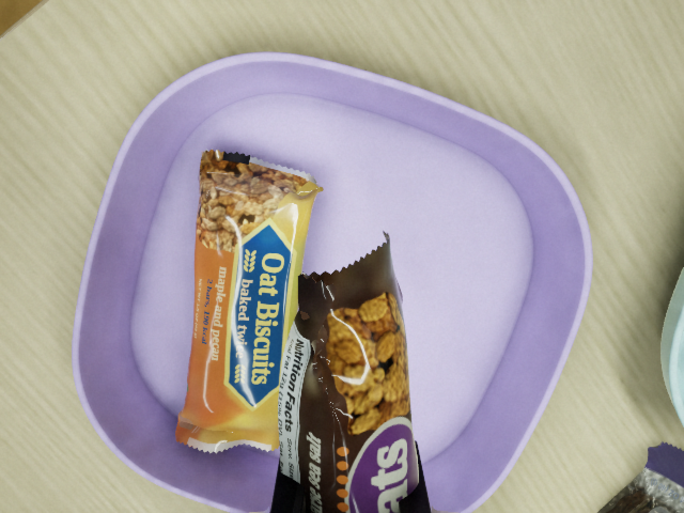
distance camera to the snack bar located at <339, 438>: 14.0 cm
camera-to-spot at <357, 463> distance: 14.2 cm
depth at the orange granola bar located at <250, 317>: 24.6 cm
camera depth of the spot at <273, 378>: 25.6 cm
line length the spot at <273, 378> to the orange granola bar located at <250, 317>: 2.7 cm
